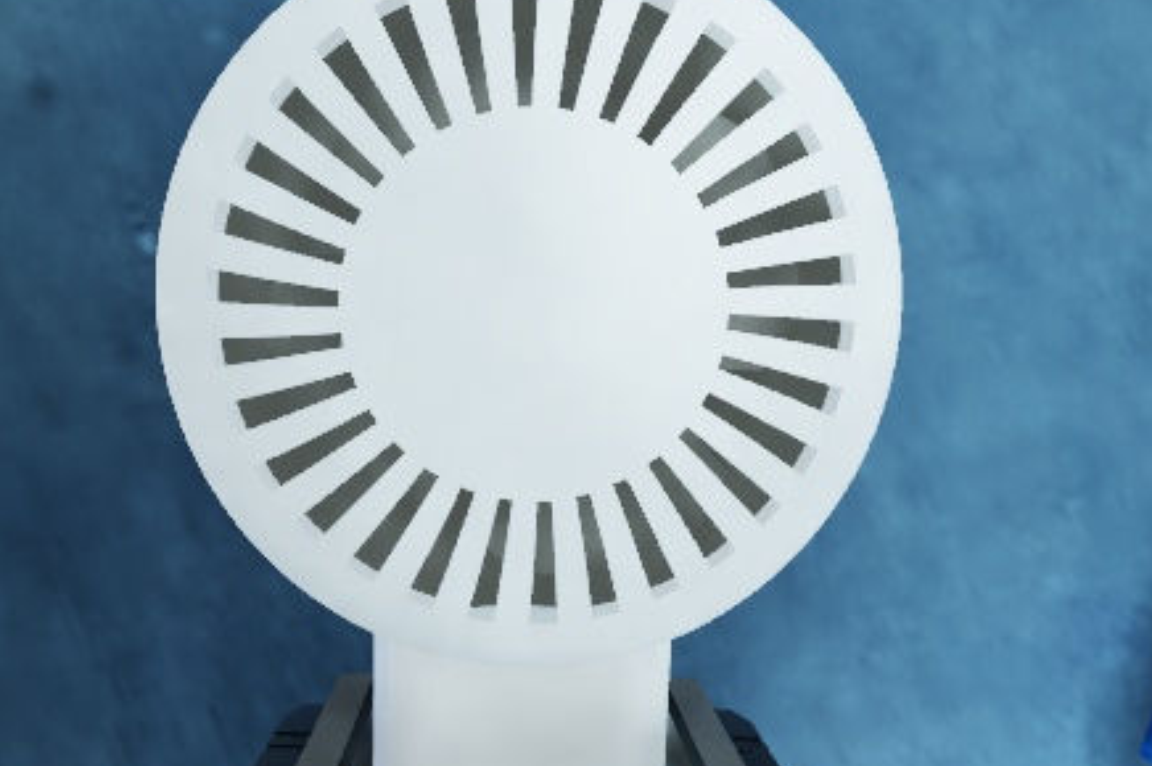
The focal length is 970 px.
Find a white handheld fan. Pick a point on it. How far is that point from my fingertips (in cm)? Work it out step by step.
Where the fingertips would meet: pixel (518, 749), depth ≈ 14.8 cm
White handheld fan: pixel (513, 228), depth ≈ 11.2 cm
Forward = object depth − fingertip depth = 11.2 − 14.8 = -3.6 cm
Right of the fingertips ≈ 0.0 cm
Down from the fingertips ≈ -7.1 cm
Distance = √(forward² + right² + down²) = √((-3.6)² + 0.0² + (-7.1)²) = 8.0 cm
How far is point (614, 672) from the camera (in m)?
0.127
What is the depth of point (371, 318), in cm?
11.3
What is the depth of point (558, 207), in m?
0.112
